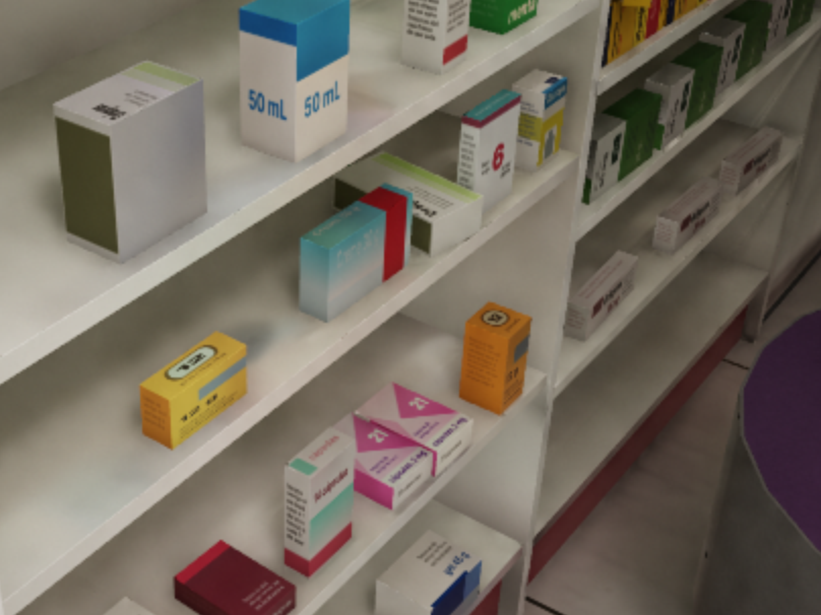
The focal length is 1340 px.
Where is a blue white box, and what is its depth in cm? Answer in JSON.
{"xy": [307, 55], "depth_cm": 75.1}
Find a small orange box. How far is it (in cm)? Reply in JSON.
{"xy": [504, 366], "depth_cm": 113.6}
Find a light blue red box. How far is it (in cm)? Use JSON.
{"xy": [362, 246], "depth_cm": 89.2}
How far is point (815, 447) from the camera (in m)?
1.137
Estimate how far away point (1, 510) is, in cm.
74.0
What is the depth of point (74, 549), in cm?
71.6
